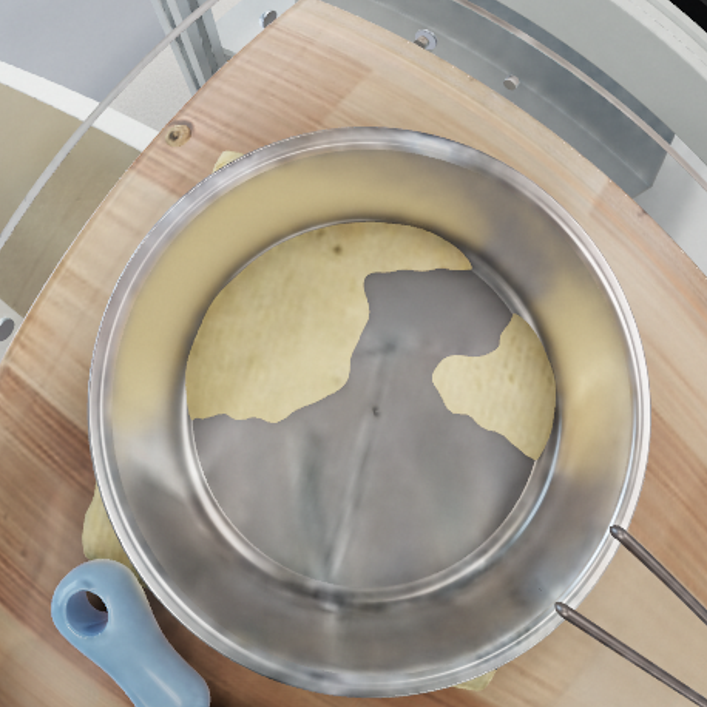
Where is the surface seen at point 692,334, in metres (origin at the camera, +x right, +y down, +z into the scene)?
(0.097, -0.010, 0.112)

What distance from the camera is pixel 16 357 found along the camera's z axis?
100mm

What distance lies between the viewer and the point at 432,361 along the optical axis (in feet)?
0.328

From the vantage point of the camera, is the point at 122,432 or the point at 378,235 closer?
the point at 122,432

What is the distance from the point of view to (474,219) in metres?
0.092

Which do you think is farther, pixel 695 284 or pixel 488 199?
pixel 695 284

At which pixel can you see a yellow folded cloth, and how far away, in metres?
(295, 312), 0.098 metres

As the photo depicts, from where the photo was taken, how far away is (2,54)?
25.78 inches

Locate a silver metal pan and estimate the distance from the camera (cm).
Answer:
(257,544), 9.3 cm

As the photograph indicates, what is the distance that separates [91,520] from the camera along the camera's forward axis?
9.1 cm

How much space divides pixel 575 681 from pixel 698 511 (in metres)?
0.061

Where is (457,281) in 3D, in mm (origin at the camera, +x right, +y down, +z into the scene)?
(23, -16, 102)

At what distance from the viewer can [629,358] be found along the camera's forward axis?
0.076 meters

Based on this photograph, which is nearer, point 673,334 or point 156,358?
point 156,358

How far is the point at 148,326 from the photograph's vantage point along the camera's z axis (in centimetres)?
7.9

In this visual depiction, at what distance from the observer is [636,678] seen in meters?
0.100

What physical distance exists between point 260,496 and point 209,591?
2.5 centimetres

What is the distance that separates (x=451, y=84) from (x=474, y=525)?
0.372 ft
